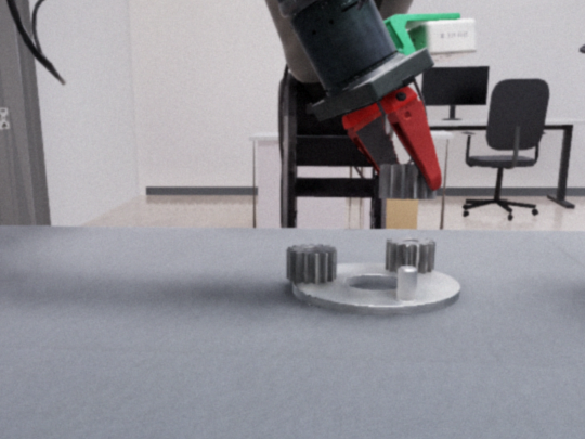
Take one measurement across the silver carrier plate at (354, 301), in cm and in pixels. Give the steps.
Physical span ≈ 13.5 cm
Edge pixels: (292, 289), (460, 289)
Apparent span = 460 - 292 = 168 px
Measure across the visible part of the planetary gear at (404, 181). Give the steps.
Physical span ≈ 3.4 cm
Edge pixels: (379, 181), (424, 181)
Apparent span = 424 - 379 = 45 px
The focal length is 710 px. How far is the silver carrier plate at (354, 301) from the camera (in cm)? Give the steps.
Depth = focal length × physical span / apparent span = 710 × 13.5 / 168 = 57.1 cm
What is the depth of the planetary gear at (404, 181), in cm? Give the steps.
Depth = focal length × physical span / apparent span = 710 × 3.4 / 45 = 53.6 cm
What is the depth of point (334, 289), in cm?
57.3
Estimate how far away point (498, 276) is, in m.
0.634
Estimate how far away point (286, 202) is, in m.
1.147
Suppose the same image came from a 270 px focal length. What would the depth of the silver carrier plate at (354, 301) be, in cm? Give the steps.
Depth = focal length × physical span / apparent span = 270 × 13.5 / 168 = 21.7 cm
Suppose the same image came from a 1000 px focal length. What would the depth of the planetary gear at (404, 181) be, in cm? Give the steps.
Depth = focal length × physical span / apparent span = 1000 × 3.4 / 45 = 75.6 cm
